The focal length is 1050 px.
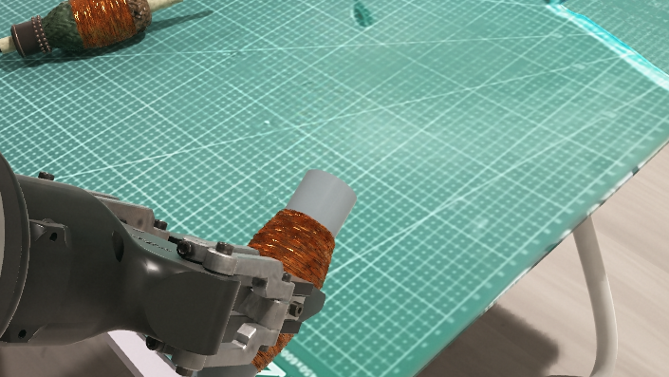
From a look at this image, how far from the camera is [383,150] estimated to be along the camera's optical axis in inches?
24.11

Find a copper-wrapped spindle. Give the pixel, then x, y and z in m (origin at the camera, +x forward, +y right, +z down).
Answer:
(79, 14), at (0.693, -0.168, -0.114)

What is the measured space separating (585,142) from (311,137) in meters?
0.159

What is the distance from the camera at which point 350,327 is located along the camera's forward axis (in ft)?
1.694

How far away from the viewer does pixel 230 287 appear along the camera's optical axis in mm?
316

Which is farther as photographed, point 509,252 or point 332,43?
point 332,43

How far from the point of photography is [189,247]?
0.324 m

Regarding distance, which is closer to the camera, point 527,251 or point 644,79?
point 527,251

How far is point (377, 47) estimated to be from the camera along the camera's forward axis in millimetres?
690

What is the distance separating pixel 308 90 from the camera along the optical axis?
0.661 m

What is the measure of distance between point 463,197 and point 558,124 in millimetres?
83

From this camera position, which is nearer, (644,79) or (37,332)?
(37,332)

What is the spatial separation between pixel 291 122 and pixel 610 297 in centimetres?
29.6

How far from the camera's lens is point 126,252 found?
0.309m

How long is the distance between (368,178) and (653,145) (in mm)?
162

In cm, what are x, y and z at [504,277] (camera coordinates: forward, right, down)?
(53.2, 8.6, 4.5)

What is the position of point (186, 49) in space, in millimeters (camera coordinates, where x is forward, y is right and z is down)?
(707, -99, -93)

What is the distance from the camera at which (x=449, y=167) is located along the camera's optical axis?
0.597 meters
